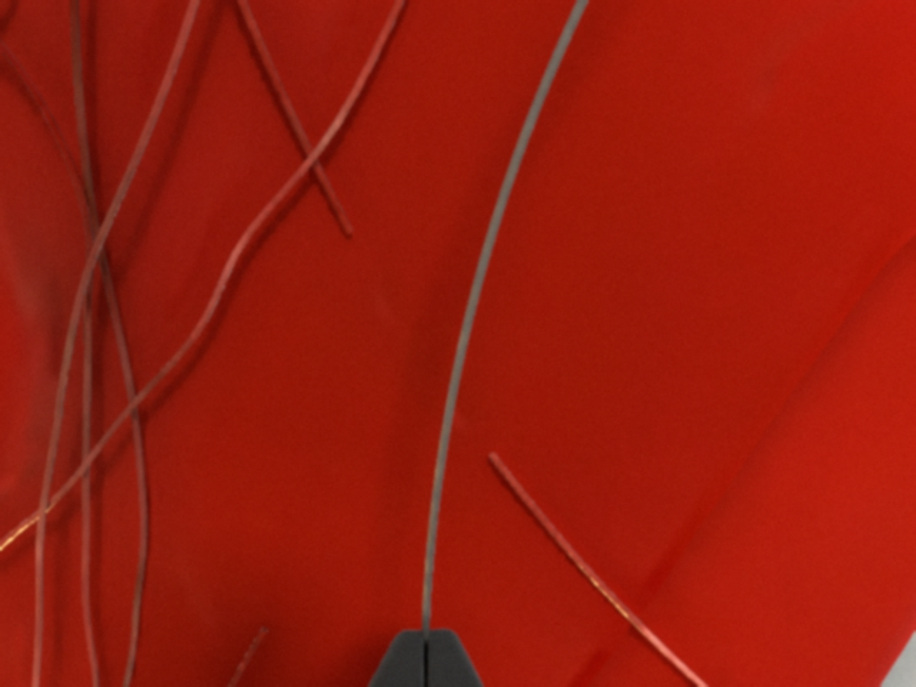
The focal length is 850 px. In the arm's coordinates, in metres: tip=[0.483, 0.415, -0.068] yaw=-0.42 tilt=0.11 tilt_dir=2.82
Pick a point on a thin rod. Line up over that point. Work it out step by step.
Thin rod: pixel (540, 517)
Spot straight below the gripper: (447, 531)
Offset right in the picture ≈ 0.014 m
Offset up in the picture ≈ 0.005 m
Picture right, in the arm's axes = (cos(yaw), sin(yaw)) = (cos(-0.42), sin(-0.42)) = (0.913, -0.408)
Picture up, in the arm's axes = (-sin(yaw), cos(yaw)) = (0.408, 0.913)
Move = offset right * picture right + offset up * picture up = 0.014 * (0.913, -0.408) + 0.005 * (0.408, 0.913) = (0.015, -0.001) m
Goal = tip + move = (0.483, 0.415) + (0.015, -0.001) = (0.498, 0.414) m
Length of the move = sqrt(0.015^2 + (-0.001)^2) = 0.015 m
Lined up already (within 0.02 m)? 0.015 < 0.02, so yes
